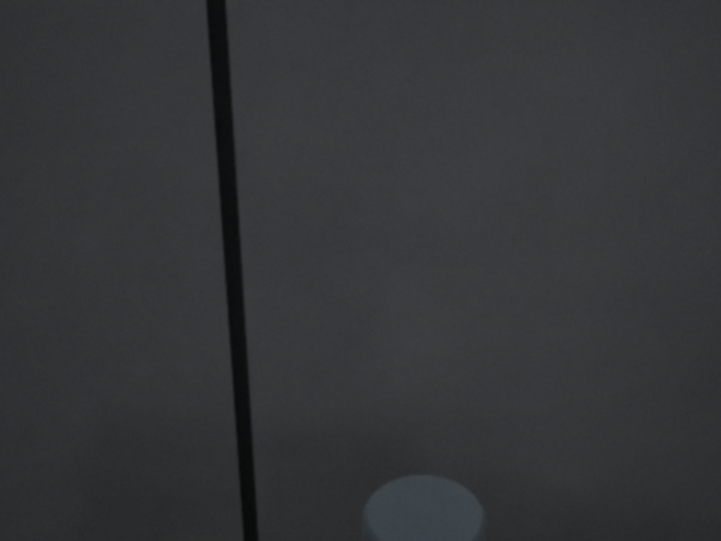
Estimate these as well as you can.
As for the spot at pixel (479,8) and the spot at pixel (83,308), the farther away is the spot at pixel (83,308).
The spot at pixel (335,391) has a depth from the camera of 316 millimetres.
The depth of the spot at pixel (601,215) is 284 millimetres.
